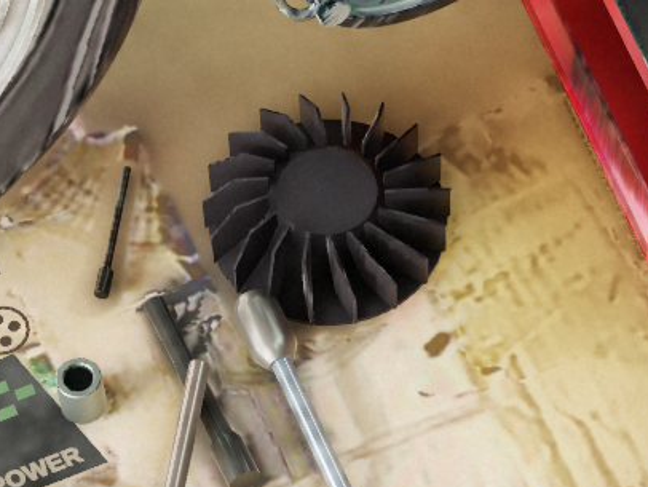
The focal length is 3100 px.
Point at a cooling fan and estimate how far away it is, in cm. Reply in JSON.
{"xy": [353, 205], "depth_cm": 157.6}
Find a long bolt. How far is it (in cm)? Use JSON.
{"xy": [106, 275], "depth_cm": 158.4}
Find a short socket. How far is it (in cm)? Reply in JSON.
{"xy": [80, 387], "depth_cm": 153.5}
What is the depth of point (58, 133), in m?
1.534
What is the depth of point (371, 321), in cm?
158.1
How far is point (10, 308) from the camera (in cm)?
158.4
